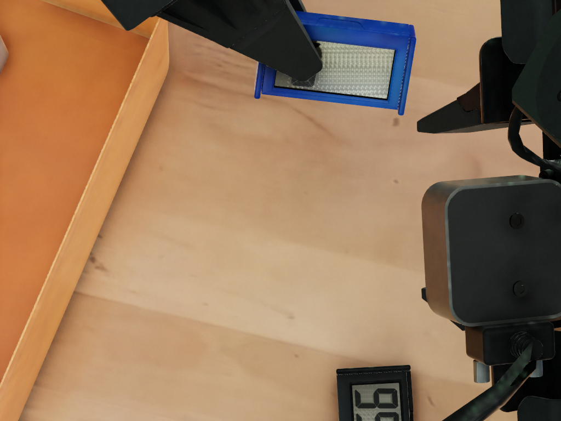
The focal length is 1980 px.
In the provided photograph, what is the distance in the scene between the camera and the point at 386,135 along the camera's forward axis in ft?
3.075

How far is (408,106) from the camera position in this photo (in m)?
0.941

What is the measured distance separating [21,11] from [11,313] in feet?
0.496

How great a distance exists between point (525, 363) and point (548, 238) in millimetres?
46

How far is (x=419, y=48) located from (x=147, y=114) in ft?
0.442

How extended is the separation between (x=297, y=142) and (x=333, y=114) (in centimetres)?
2.2

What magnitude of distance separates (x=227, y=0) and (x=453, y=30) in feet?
0.731

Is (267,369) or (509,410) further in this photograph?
(267,369)

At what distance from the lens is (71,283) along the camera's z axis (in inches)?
35.67

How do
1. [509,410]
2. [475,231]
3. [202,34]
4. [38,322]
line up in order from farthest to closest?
[38,322], [202,34], [509,410], [475,231]

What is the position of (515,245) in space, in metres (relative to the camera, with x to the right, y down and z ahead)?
(0.074, 0.011, 0.621)

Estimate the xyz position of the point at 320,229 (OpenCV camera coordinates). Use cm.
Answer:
(1.9, 0.9, 92.5)

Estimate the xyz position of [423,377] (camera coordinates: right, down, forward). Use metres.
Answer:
(0.065, 0.076, 0.902)

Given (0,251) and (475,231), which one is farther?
(0,251)

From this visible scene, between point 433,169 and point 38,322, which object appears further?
point 433,169

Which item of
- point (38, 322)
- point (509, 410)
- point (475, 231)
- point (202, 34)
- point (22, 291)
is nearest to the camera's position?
point (475, 231)

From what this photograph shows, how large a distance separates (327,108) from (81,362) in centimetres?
16.7

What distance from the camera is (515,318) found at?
2.044 feet

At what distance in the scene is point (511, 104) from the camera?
673mm

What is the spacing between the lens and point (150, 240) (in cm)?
92.7

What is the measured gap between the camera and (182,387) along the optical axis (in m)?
0.906

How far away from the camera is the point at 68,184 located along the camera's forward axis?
0.935 meters

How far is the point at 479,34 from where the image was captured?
0.950 metres
